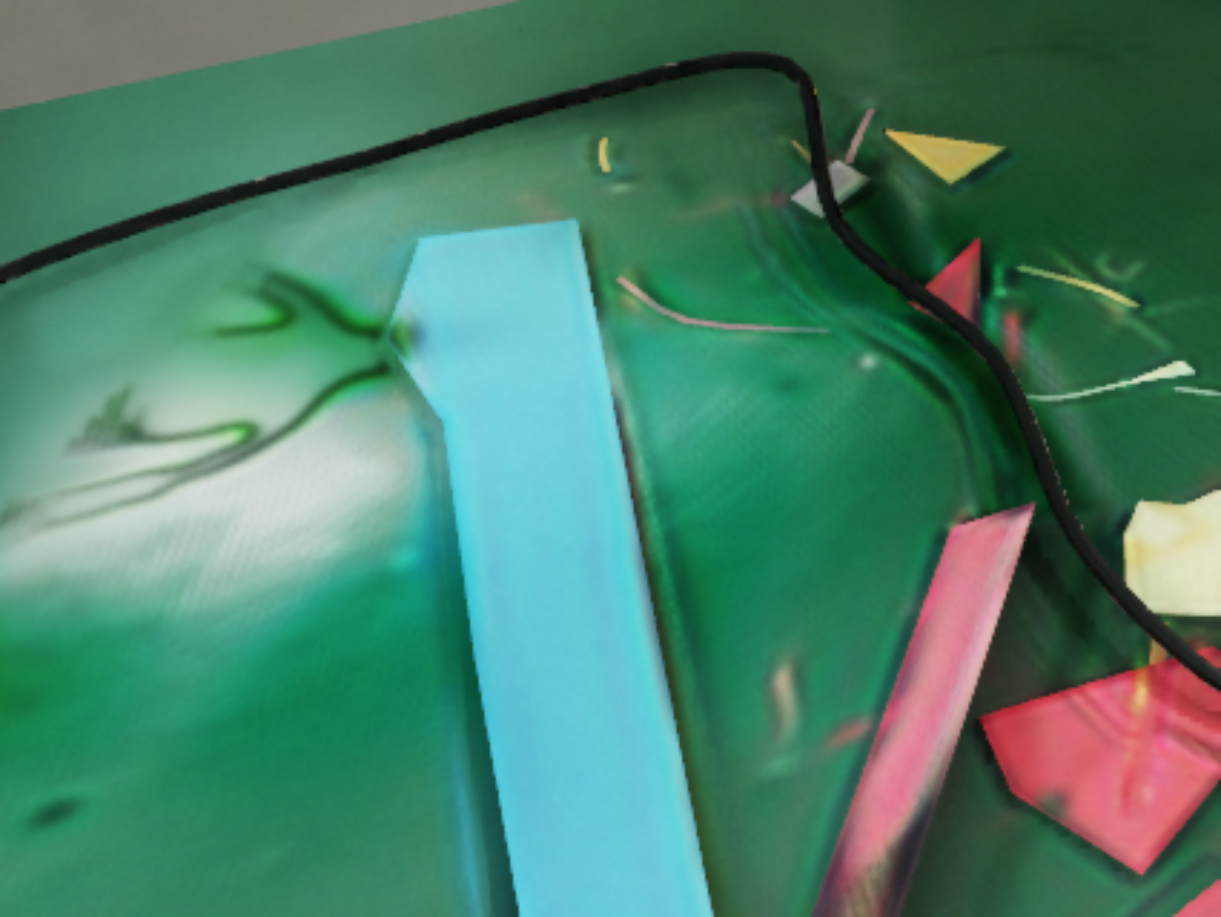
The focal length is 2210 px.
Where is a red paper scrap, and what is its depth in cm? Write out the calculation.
Location: (1159, 763)
Endpoints: (1092, 682), (1149, 868)
Size in pixels = √((1149 - 1092)² + (868 - 682)²) = 195 px
True size ≈ 3.8 cm
Distance = focal length × true size / size in pixels = 2210 × 3.8 / 195 = 43.1 cm
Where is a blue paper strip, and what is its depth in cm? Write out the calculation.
Location: (497, 356)
Endpoints: (467, 596), (644, 562)
Size in pixels = √((644 - 467)² + (596 - 562)²) = 180 px
True size ≈ 3.6 cm
Distance = focal length × true size / size in pixels = 2210 × 3.6 / 180 = 44.2 cm
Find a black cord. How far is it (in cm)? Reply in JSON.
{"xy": [912, 287], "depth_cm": 46.4}
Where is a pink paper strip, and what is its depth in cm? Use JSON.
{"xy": [935, 723], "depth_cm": 40.7}
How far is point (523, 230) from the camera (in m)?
0.492
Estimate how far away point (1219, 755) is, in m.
0.406
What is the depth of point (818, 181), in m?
0.481
